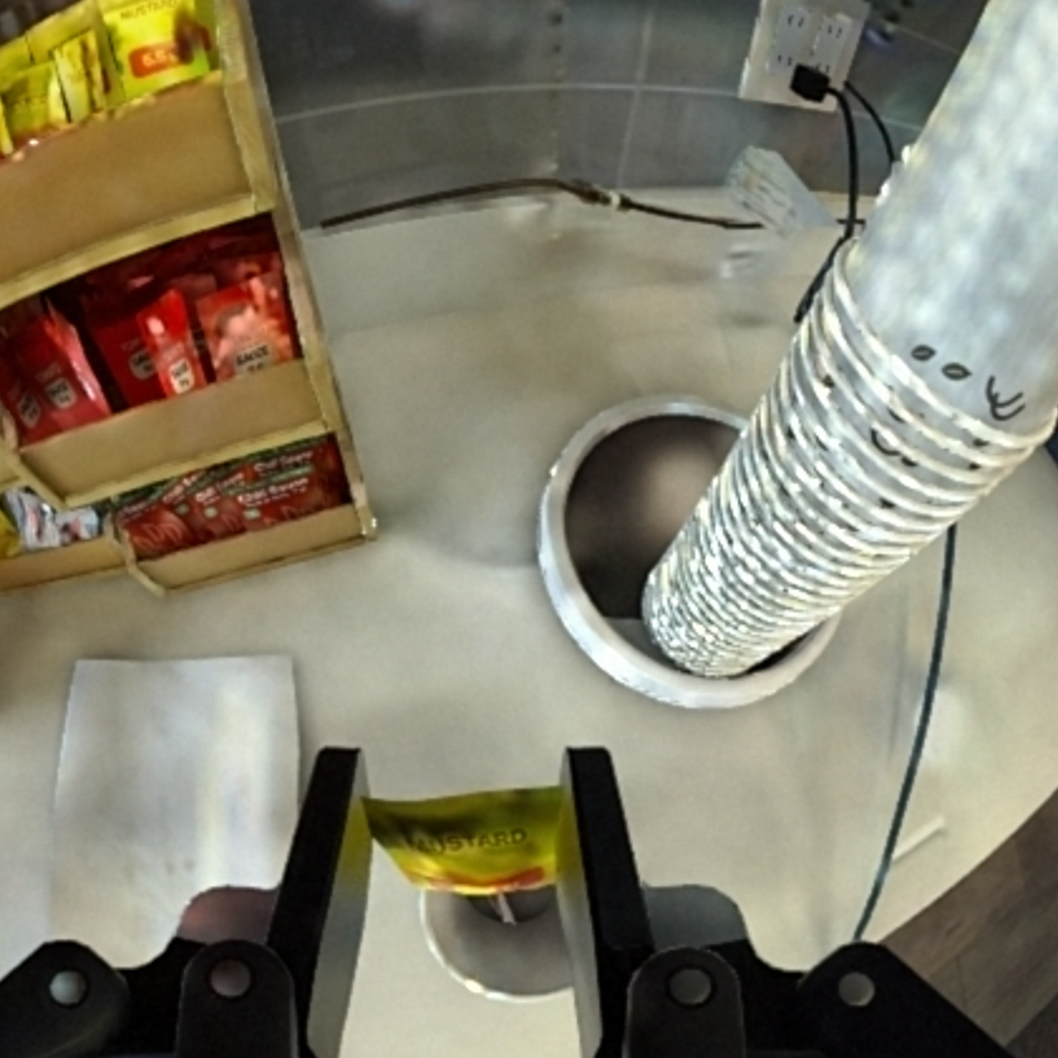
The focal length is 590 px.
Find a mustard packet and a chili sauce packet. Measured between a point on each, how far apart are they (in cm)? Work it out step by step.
Mustard packet: pixel (484, 857), depth ≈ 8.7 cm
Chili sauce packet: pixel (290, 494), depth ≈ 34.7 cm
Gap in the image plane ≈ 12.9 cm
Depth gap = 34.7 - 8.7 = 26.0 cm
Straight-line distance = √(gap in the image plane² + depth gap²) = √(12.9² + 26.0²) = 29.0 cm
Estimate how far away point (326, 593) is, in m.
0.38
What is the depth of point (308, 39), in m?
0.28
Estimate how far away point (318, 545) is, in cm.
38.5
